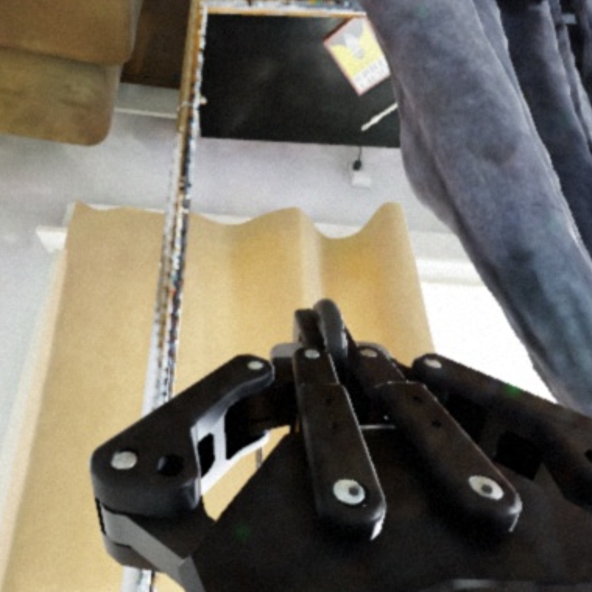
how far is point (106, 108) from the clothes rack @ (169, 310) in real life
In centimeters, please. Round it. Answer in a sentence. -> From the clothes rack @ (169, 310) to point (106, 108) it is 101 cm.
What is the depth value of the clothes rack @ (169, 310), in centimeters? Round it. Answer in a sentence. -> Measured from the camera, the clothes rack @ (169, 310) is 33 cm away.
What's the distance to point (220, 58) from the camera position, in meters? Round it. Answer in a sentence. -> Point (220, 58) has a depth from the camera of 1.07 m.
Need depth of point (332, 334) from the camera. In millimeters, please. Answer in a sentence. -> The depth of point (332, 334) is 133 mm.
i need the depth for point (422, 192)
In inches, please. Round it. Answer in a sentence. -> From the viewpoint of this photo, point (422, 192) is 15 in away.
